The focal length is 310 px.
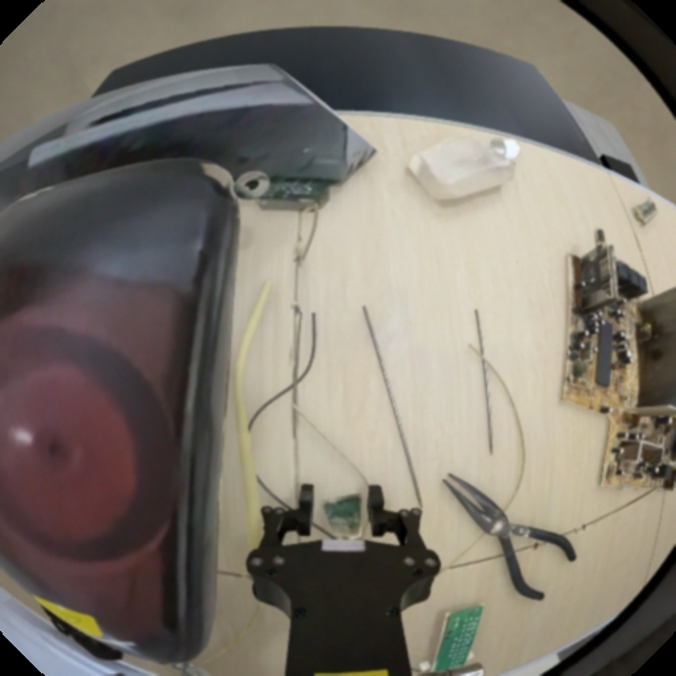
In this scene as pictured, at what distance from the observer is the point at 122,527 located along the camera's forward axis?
92 mm

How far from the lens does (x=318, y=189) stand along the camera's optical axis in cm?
23.0

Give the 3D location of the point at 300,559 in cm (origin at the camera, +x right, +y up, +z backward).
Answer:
(-1.7, -10.1, -11.5)

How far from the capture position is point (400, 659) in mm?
63

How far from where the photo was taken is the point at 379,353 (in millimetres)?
209

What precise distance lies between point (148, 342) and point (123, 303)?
2.1cm

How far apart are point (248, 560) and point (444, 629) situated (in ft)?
0.594

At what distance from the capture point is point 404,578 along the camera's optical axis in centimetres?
10.3

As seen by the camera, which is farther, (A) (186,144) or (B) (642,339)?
(B) (642,339)

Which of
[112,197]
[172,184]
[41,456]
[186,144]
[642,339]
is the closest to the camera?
[41,456]

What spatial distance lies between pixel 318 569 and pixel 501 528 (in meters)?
0.150

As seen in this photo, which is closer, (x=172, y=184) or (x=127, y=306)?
(x=127, y=306)

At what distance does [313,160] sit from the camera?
19.4 cm

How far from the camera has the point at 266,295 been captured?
0.207 m

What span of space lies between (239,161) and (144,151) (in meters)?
0.074

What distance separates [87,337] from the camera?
0.099 metres

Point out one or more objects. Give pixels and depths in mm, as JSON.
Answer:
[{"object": "small green block", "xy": [339, 507], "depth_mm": 183}, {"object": "dark red-centred housing", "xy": [155, 270], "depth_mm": 123}, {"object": "translucent plastic bottle", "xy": [470, 164], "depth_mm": 230}, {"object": "needle nose pliers", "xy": [485, 519], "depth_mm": 178}, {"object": "pale yellow cable", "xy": [254, 534], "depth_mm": 145}]

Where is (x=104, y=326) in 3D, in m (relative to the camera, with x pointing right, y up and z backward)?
(-0.098, 0.005, -0.104)
